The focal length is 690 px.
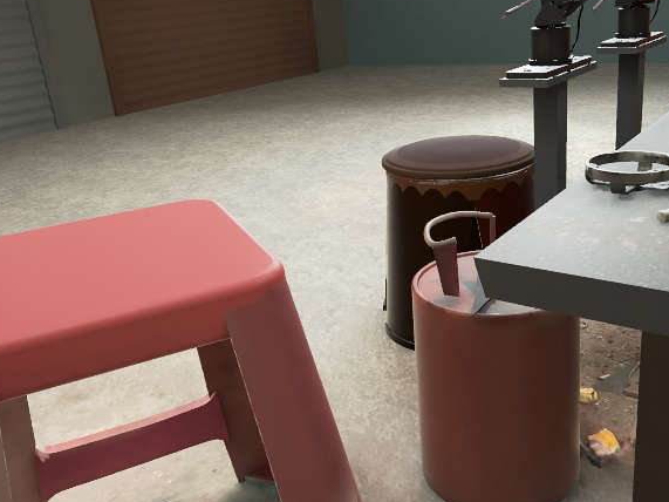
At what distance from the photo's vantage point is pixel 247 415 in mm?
1053

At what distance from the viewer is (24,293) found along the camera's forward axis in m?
0.624

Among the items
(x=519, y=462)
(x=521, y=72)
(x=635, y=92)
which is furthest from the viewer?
(x=635, y=92)

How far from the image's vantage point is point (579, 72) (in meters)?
1.117

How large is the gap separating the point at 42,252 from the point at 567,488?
0.758 m

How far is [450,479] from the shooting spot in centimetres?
98.0

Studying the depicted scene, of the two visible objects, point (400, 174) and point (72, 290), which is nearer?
point (72, 290)

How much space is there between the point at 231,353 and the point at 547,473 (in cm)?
46.9

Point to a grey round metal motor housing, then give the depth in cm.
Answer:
(625, 187), 75.8 cm

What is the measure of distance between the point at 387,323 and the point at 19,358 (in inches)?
41.55

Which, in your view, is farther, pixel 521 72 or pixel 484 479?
pixel 521 72

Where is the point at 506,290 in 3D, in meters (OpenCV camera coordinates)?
(0.162, 0.037, 0.643)

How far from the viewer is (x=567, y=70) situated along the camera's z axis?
3.581ft

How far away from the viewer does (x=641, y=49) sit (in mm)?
1343

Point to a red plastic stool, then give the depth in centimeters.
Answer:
[263, 359], 61.3 centimeters

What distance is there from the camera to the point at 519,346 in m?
0.870

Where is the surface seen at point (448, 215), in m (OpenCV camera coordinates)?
(0.163, -0.051, 0.983)

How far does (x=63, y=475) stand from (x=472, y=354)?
56.7 centimetres

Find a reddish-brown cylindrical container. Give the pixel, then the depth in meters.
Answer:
[492, 363], 0.881 meters

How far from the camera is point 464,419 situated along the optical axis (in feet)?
3.041
